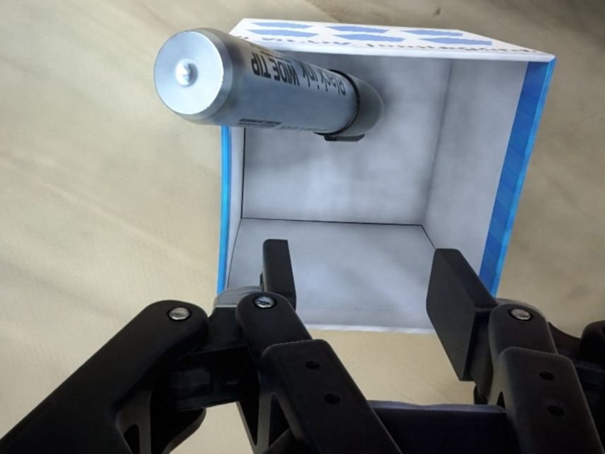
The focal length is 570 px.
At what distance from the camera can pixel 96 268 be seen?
279mm

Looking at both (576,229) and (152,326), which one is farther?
(576,229)

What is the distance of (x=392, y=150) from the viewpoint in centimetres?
25.8

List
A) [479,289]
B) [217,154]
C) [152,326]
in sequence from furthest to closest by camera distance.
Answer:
[217,154]
[479,289]
[152,326]

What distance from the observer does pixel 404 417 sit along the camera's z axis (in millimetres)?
97

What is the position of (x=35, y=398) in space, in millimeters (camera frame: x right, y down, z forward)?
(-147, 94, 310)

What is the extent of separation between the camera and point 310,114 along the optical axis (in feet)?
0.54

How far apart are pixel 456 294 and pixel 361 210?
122 mm

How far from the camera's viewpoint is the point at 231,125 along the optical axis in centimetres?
13.6

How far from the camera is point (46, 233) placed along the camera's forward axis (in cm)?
27.1

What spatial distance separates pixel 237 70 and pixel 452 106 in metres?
0.14

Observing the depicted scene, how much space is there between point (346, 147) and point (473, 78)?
0.210 ft

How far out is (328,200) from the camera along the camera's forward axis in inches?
10.49

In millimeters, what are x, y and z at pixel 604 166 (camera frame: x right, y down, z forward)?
(139, -28, 268)

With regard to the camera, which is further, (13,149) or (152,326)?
(13,149)

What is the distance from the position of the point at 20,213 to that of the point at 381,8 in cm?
18.9

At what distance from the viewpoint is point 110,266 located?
27.9cm

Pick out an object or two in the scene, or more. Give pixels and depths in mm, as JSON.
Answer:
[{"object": "marker", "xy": [250, 98], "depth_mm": 127}]
